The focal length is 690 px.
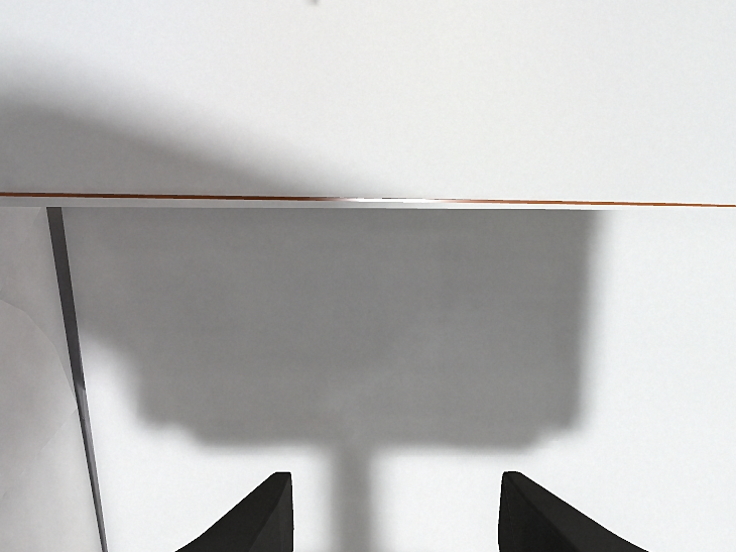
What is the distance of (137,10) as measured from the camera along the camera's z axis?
6.0 cm

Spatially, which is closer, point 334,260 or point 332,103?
point 332,103

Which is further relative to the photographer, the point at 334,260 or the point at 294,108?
the point at 334,260

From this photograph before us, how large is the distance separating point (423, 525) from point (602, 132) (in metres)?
0.125

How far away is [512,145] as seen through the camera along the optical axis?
0.080 metres

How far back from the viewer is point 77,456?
0.163 m

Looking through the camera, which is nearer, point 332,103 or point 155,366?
point 332,103

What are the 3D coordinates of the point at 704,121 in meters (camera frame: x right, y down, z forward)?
(0.037, -0.017, 0.075)

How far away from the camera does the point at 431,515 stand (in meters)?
0.172

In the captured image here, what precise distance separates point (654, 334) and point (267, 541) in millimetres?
107

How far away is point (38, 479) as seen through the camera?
145 millimetres

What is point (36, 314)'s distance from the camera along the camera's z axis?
14.6 cm

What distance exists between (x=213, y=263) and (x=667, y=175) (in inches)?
4.02

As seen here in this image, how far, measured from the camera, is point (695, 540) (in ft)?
0.569

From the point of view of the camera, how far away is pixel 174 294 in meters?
0.159

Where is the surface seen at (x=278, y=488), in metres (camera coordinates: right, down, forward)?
(-0.013, 0.032, 0.104)

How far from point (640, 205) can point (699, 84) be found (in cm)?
2.5

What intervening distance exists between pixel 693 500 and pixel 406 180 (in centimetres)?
13.1

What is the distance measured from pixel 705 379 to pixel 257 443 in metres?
0.108

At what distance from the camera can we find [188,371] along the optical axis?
16.4cm

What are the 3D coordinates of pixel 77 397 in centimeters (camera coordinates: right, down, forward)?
(-7.0, 2.9, 16.6)
